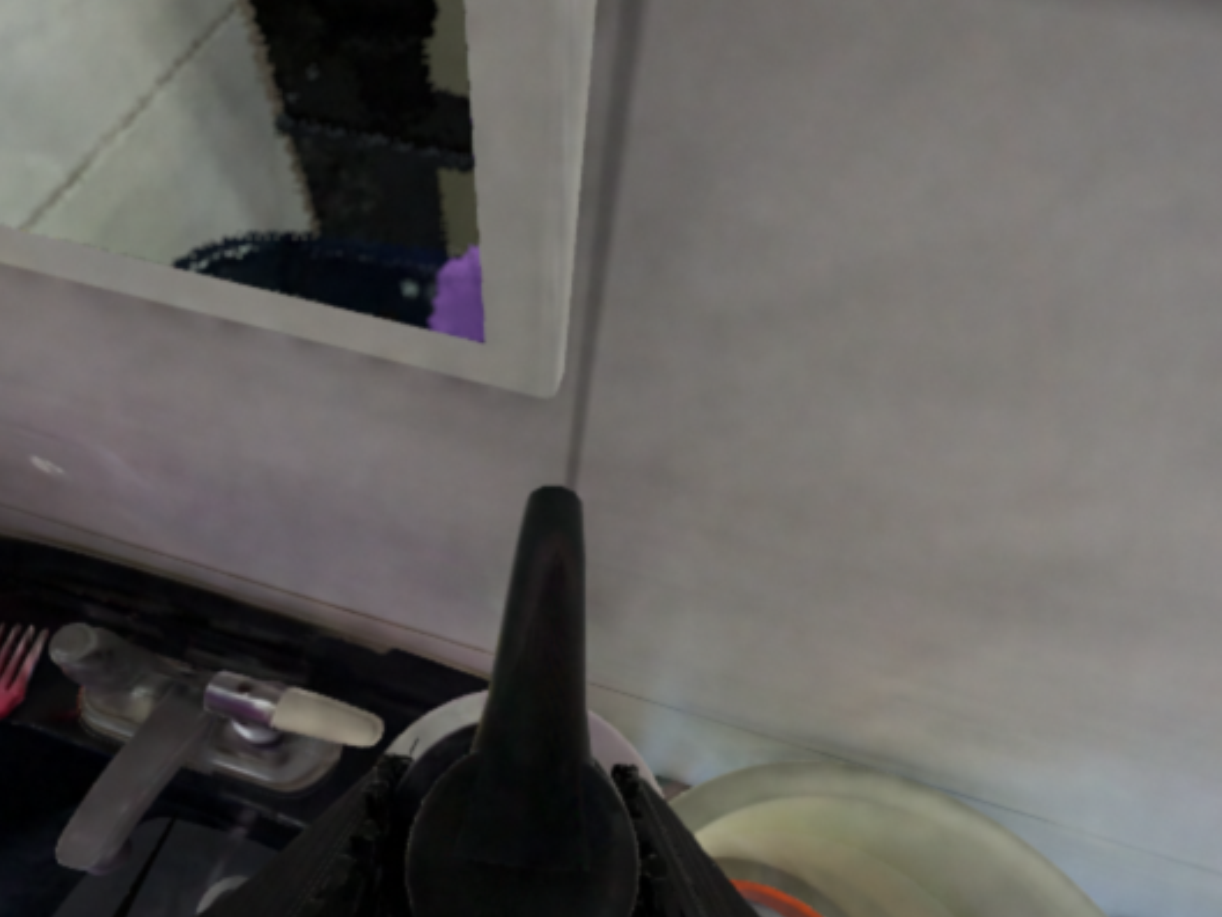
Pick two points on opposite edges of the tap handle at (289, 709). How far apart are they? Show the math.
Real size ≈ 8.3 cm
Endpoints: (206, 690), (381, 732)
Apparent size = √((381 - 206)² + (732 - 690)²) = 180 px
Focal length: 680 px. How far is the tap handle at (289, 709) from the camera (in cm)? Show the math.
Depth = focal length · real size / apparent size = 680 · 8.3 / 180 = 31.4 cm
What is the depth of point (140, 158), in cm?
11.5
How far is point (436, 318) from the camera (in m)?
0.127
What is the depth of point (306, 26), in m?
0.087
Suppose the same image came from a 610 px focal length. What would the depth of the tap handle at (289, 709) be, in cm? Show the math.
Depth = focal length · real size / apparent size = 610 · 8.3 / 180 = 28.1 cm
